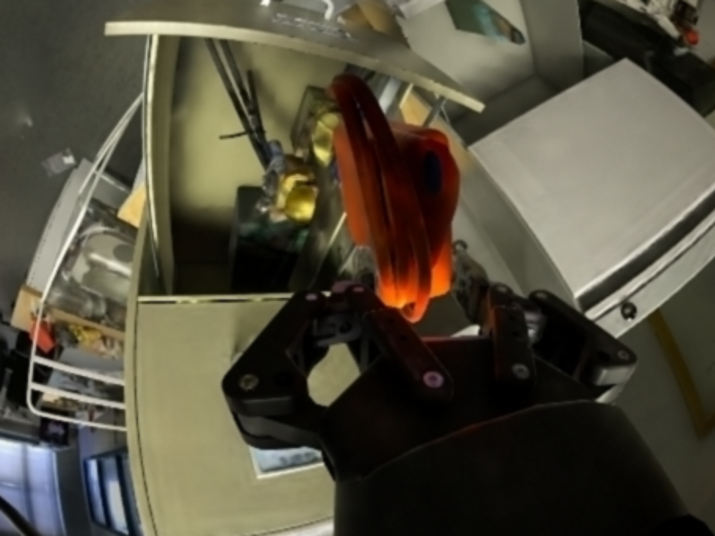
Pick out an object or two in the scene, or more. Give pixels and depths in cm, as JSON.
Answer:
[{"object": "small black tripod", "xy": [275, 154], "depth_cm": 37.7}, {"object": "dark case", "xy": [275, 248], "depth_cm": 63.2}]

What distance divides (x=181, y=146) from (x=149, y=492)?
0.553 metres

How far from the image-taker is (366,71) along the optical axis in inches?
16.27

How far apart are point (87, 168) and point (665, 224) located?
216.5 cm

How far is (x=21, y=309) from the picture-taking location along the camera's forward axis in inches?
30.34

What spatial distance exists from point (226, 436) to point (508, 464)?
1.173 ft

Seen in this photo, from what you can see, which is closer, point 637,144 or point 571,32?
point 637,144

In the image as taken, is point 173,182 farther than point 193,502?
Yes

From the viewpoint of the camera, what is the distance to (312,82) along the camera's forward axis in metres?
0.483

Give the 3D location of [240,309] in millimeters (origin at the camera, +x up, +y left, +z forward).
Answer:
(-58, 161, 411)

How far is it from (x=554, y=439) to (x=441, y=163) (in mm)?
89

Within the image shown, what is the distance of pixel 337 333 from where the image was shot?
0.118m

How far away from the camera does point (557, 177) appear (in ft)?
1.122

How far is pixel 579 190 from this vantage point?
12.64 inches

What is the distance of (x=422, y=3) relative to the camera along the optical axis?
0.792 ft

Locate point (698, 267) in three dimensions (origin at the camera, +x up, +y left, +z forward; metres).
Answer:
(0.000, -0.394, 0.207)

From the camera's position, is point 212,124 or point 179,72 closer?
point 179,72

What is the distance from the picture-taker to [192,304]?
1.258 ft
